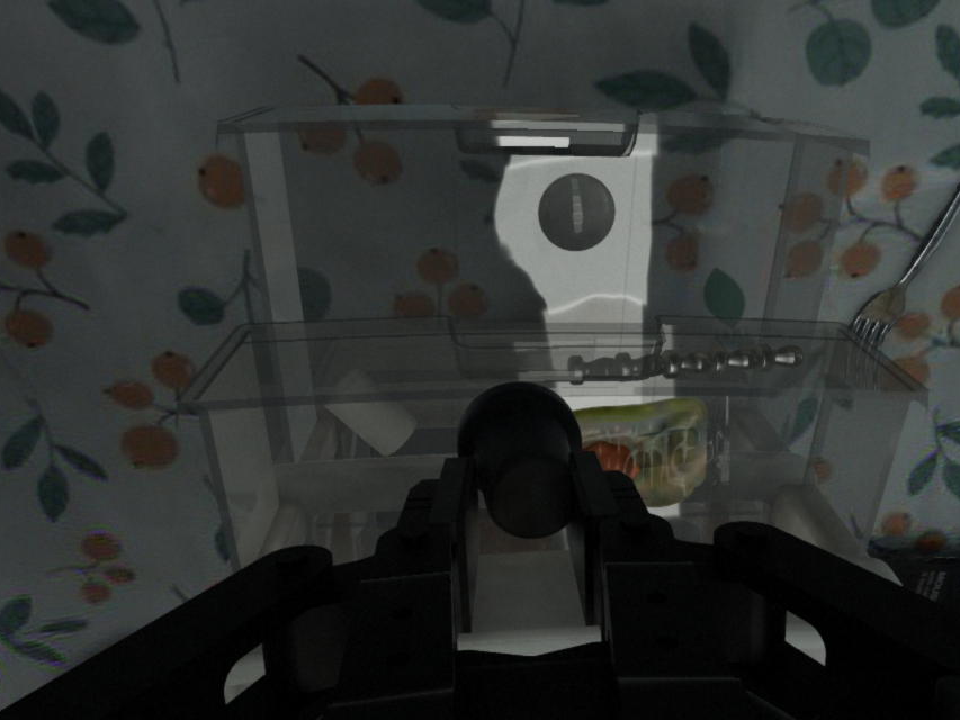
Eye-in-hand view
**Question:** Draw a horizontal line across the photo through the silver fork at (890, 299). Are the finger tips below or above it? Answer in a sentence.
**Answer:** The finger tips appear below the silver fork at (890, 299) in the photo.

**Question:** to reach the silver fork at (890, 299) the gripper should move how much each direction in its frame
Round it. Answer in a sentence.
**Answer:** The hand-frame displacement from the fingertips to the silver fork is 8 inches to the right, 1 inch up and 9 inches forward.

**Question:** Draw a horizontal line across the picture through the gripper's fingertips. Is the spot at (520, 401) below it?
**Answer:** No.

